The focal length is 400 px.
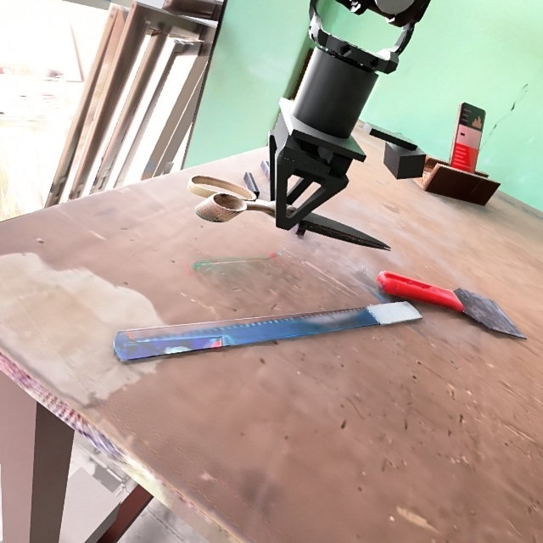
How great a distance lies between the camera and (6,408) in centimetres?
30.6

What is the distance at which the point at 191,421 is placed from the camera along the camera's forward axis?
0.238 m

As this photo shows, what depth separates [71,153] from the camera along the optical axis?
127.7 cm

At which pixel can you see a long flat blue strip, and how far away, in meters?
(172, 336), 0.283 meters

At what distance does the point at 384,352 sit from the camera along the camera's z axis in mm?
359

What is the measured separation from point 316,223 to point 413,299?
14.7 cm

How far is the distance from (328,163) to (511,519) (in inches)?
11.46

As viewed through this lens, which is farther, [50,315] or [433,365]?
[433,365]

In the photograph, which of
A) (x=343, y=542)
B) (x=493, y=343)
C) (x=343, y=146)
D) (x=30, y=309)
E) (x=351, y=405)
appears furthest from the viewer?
(x=493, y=343)

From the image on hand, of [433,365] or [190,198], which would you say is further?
[190,198]

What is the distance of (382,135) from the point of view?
1.161 feet

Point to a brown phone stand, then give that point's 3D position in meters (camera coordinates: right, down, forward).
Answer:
[476,187], at (0.456, -0.186, 0.886)

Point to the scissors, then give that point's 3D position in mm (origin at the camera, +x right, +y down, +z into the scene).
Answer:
(232,204), at (-37, -63, 375)

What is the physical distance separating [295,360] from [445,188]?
704 millimetres

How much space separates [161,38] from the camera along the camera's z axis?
1.155 m

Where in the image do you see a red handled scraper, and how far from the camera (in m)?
[480,305], 0.496 m

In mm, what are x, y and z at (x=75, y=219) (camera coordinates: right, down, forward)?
(-176, -47, 357)

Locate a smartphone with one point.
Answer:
(458, 156)

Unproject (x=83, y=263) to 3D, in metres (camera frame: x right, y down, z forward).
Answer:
(-0.149, -0.006, 0.315)

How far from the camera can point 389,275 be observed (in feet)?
1.480

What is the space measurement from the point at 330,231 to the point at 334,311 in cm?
8.4

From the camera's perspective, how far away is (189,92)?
1.669 metres
